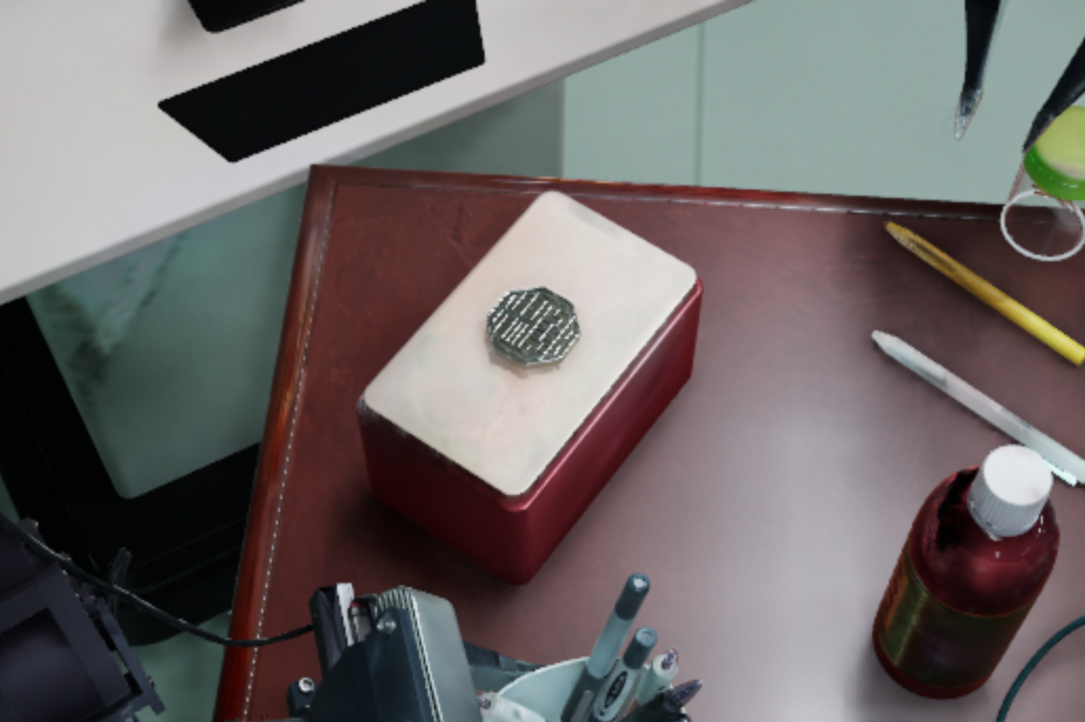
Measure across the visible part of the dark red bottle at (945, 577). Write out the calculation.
True size ≈ 5.9 cm
Edge pixels: (899, 554), (1025, 617)
Apparent size = √((1025 − 899)² + (617 − 554)²) = 141 px
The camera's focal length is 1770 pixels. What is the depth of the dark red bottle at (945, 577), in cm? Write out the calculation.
Distance = focal length × true size ÷ apparent size = 1770 × 5.9 ÷ 141 = 74.1 cm
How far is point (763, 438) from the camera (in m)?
0.893
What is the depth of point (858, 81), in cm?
193.5
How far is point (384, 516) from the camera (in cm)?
86.3
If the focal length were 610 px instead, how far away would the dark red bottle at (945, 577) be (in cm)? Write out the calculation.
Distance = focal length × true size ÷ apparent size = 610 × 5.9 ÷ 141 = 25.5 cm
